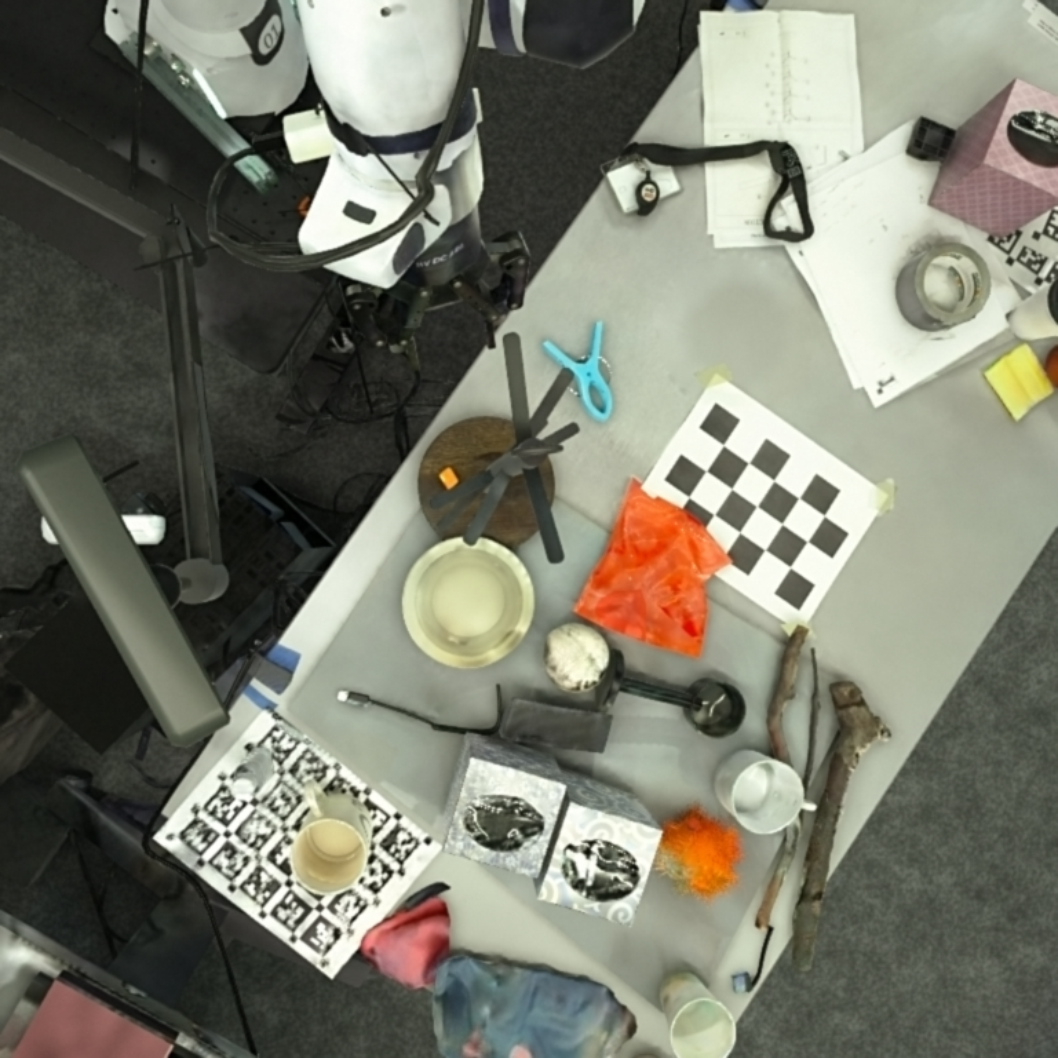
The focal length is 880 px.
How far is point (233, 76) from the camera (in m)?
0.923
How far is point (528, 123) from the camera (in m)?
1.861
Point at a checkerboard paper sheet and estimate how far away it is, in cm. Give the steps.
Location: (748, 477)
Endpoints: (672, 439), (844, 562)
Size in the image = sqrt((844 - 672)**2 + (562 - 439)**2) = 211 px
Physical size ~ 27.7 cm
Distance from the camera = focal length * physical size / size in the image = 880 * 27.7 / 211 = 115.5 cm
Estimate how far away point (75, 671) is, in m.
1.354
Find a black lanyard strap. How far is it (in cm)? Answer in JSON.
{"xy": [650, 152], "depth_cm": 110.6}
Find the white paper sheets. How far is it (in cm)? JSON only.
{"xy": [852, 227], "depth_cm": 114.4}
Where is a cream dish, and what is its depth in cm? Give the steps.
Location: (453, 579)
Endpoints: (402, 602), (534, 602)
Size in the image = 534 - 402 = 132 px
Physical size ~ 15.8 cm
Distance from the camera = focal length * physical size / size in the image = 880 * 15.8 / 132 = 105.3 cm
